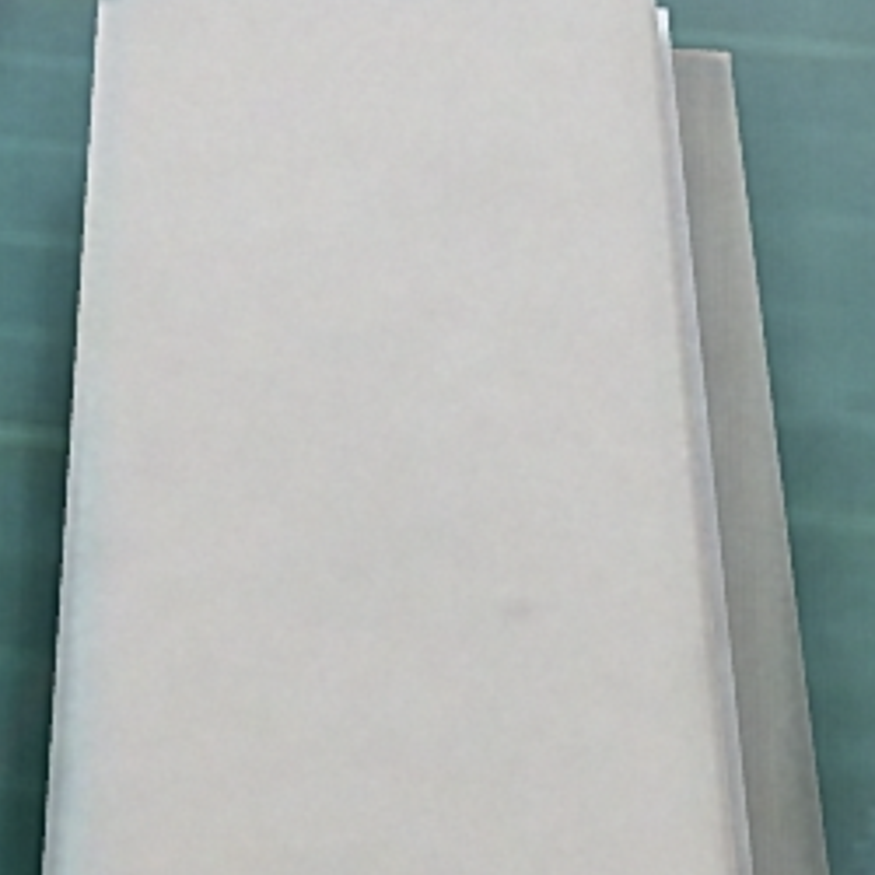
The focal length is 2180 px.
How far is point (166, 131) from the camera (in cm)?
16.0
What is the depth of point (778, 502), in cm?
15.2
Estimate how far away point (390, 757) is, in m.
0.133
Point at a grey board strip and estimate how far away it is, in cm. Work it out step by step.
Pixel: (334, 852)
Endpoints: (42, 862), (734, 862)
Size in pixels = 734 - 42 = 692 px
True size ~ 4.1 cm
Distance from the camera = focal length * true size / size in pixels = 2180 * 4.1 / 692 = 12.9 cm
